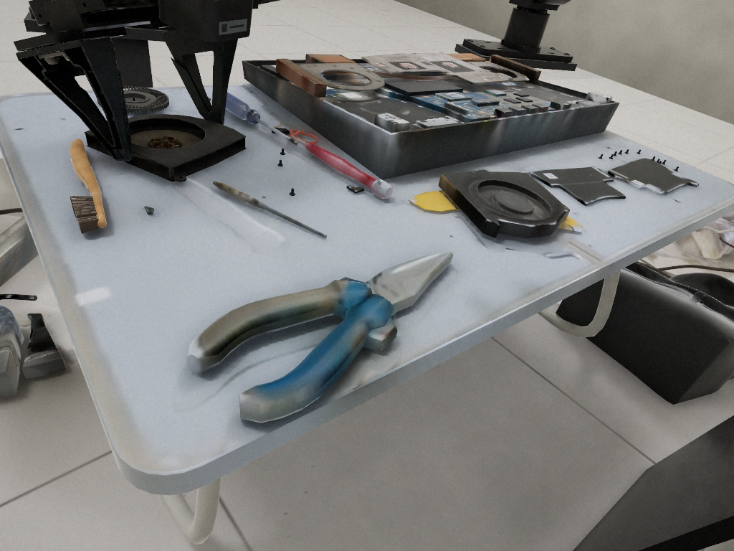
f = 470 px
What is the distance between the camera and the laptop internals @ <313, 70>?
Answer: roughly 47.7 cm
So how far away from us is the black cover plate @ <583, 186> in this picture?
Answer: roughly 43.1 cm
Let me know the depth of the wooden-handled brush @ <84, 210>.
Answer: roughly 26.6 cm
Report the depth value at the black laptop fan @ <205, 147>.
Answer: roughly 35.4 cm
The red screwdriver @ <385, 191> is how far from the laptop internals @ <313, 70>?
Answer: roughly 20.5 cm
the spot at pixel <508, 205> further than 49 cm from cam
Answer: no
